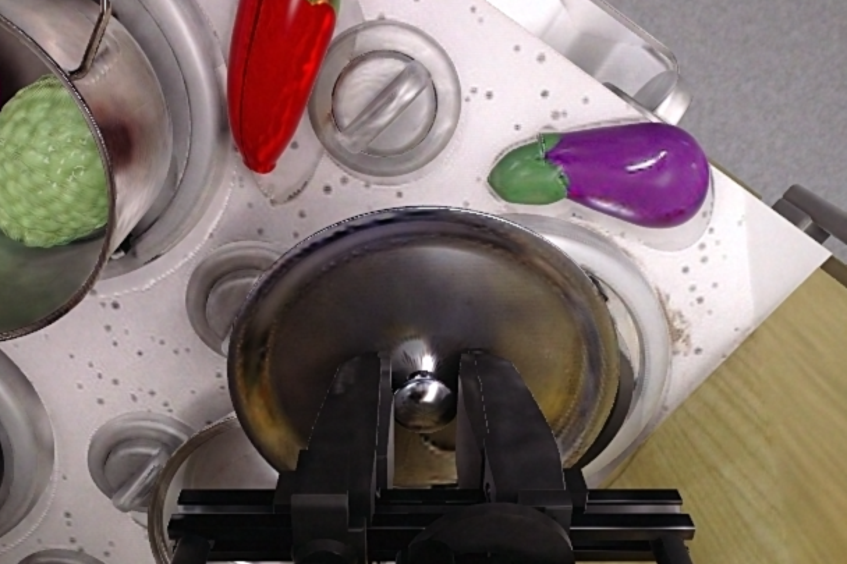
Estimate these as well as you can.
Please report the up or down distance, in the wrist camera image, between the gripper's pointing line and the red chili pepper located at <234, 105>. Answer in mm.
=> up 52 mm
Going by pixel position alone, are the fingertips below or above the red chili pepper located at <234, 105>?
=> below
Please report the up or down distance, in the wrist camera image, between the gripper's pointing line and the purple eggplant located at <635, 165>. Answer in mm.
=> up 30 mm
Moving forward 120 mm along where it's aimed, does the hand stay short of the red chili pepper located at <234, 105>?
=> no
